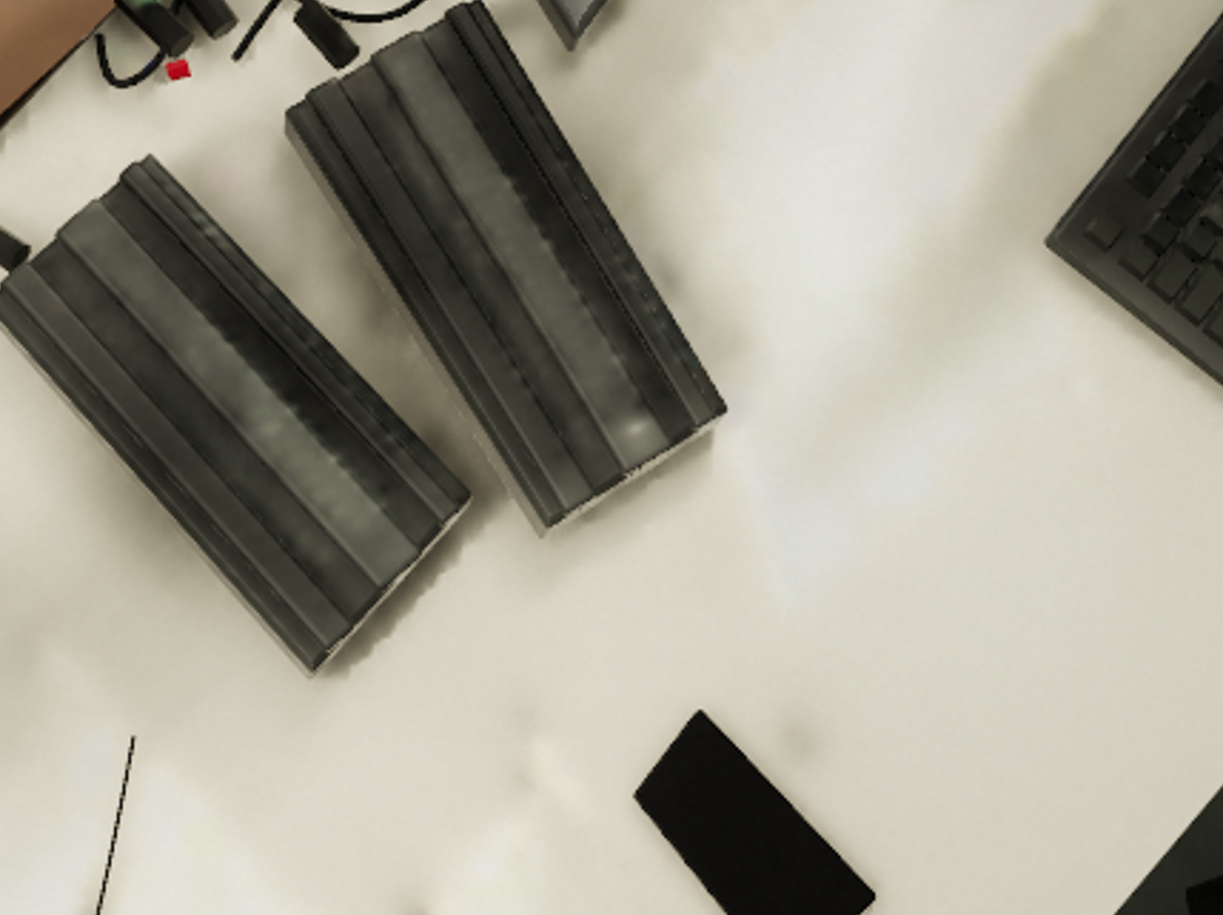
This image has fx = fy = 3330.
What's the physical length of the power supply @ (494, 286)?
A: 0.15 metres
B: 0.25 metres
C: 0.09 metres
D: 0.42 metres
B: 0.25 metres
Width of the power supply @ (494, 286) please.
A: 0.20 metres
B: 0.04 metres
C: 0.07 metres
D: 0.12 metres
D: 0.12 metres
